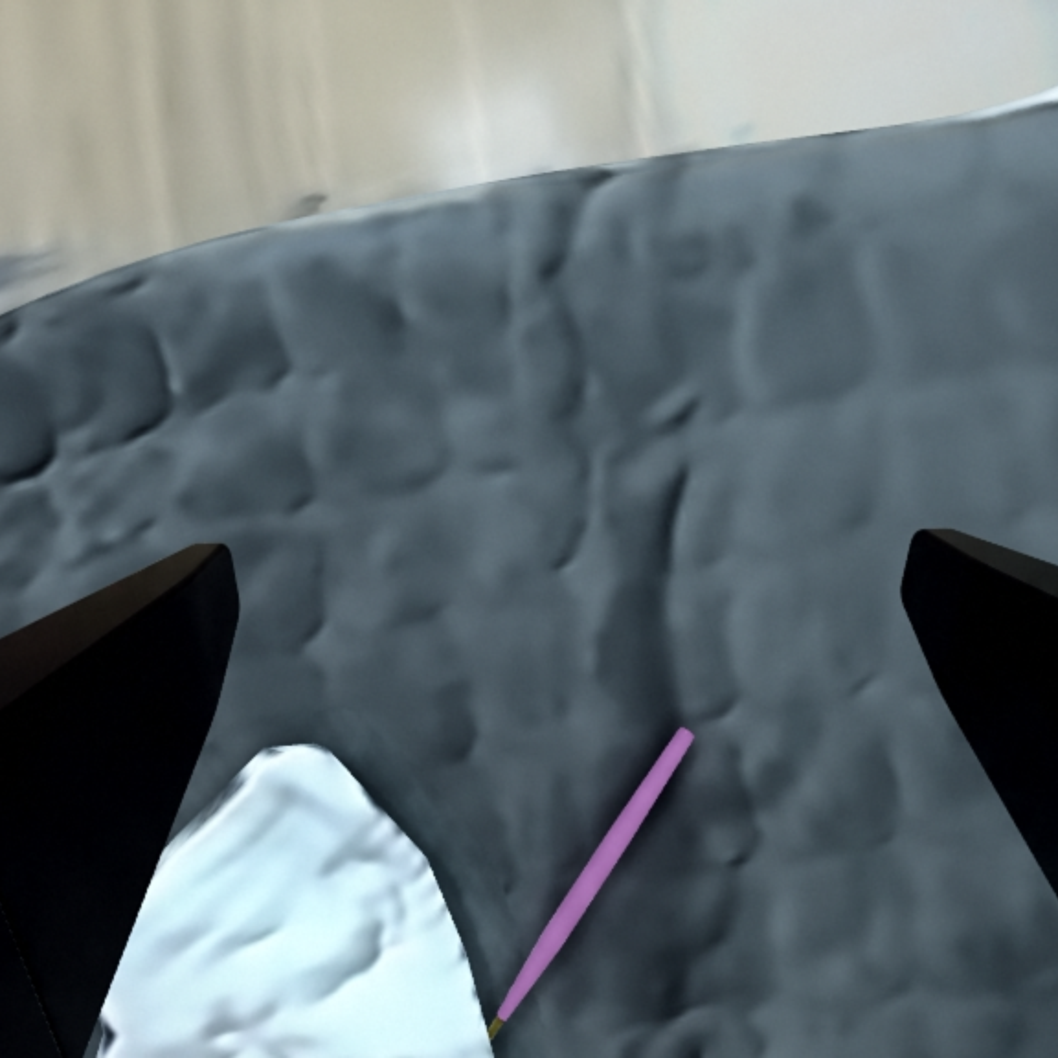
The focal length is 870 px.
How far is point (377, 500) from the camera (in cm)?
29.8
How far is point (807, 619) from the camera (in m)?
0.272
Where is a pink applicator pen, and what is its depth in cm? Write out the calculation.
Position in the image: (621, 831)
Endpoints: (488, 1037), (687, 731)
Apparent span = √((687 - 488)² + (1037 - 731)²) = 365 px
Actual span ≈ 12.0 cm
Depth = focal length × actual span / apparent span = 870 × 12.0 / 365 = 28.6 cm
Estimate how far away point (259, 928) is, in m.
0.287
